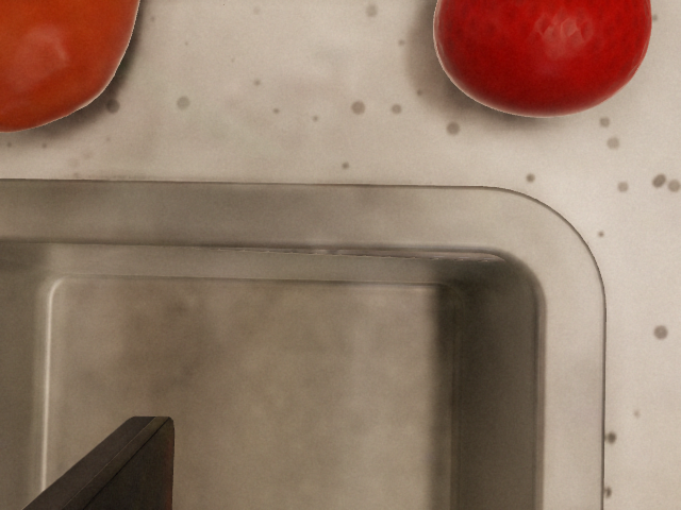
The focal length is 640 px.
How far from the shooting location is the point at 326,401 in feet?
0.702

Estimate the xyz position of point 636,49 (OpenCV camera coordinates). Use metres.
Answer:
(0.055, -0.038, 0.120)

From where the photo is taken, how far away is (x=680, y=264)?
5.64 inches

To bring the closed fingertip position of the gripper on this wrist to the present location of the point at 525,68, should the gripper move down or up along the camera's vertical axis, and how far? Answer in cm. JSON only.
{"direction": "up", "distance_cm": 6.8}

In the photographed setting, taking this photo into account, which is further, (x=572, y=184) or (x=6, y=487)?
(x=6, y=487)

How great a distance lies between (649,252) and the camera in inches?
5.66

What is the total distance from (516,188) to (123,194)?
0.091 meters

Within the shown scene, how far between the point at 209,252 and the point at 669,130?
0.111 metres

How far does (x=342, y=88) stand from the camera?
0.490ft

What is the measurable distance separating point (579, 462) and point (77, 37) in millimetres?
139

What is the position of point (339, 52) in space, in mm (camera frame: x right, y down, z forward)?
(0, -47, 150)

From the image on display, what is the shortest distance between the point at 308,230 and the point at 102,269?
8.8cm

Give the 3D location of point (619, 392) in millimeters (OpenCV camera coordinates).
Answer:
(62, 31, 143)

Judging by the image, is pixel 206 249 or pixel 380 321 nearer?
pixel 206 249

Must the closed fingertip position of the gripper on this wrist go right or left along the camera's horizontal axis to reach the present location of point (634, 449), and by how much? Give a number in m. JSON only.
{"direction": "right", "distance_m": 0.052}

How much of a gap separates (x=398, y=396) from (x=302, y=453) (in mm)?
37

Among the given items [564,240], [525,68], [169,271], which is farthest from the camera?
[169,271]

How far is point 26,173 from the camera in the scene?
0.504ft

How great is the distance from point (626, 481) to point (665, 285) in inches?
1.76

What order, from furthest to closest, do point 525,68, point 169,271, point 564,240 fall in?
1. point 169,271
2. point 564,240
3. point 525,68

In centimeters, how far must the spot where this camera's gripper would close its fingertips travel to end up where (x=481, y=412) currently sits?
9.3

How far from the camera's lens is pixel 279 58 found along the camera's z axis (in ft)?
0.494

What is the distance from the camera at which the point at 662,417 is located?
5.62 inches

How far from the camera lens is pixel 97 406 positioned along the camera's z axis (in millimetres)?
219

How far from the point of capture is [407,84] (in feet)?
0.487

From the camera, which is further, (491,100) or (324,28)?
(324,28)

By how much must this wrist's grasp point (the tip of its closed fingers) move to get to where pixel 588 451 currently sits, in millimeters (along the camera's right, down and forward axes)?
(41, 10, 44)
